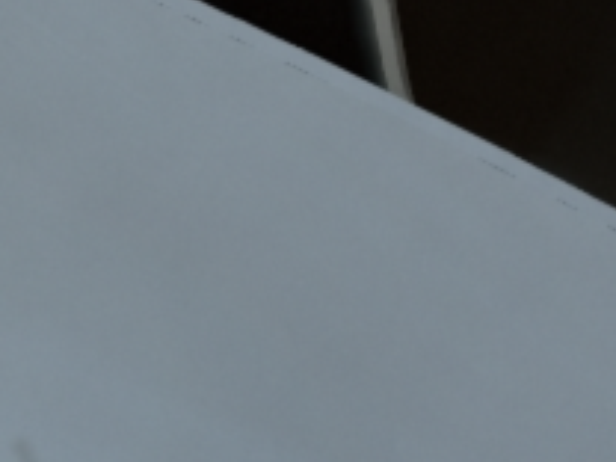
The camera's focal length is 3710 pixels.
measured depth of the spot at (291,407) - 0.550 m
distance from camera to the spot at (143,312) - 0.550 m
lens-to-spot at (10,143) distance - 0.556 m
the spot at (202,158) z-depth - 0.566 m
